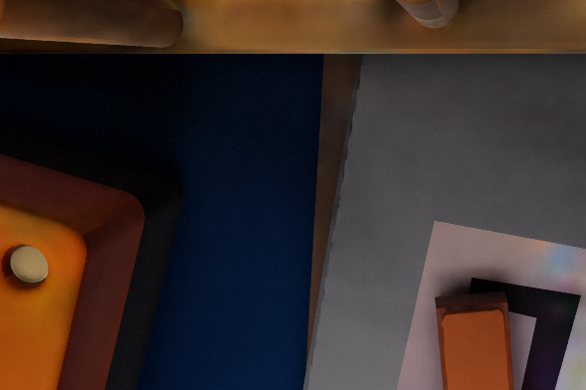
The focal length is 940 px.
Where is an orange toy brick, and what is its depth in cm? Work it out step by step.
Pixel: (466, 322)
Edges: (440, 369), (512, 363)
Size in pixels = √((512 - 440)² + (369 - 363)²) = 72 px
True size ≈ 1.6 cm
Depth = focal length · true size / size in pixels = 940 · 1.6 / 72 = 20.9 cm
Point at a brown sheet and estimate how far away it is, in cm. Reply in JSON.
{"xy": [331, 132], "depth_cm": 20.8}
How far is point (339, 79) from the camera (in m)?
0.205
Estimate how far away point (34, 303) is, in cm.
14.6
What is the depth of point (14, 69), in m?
0.207
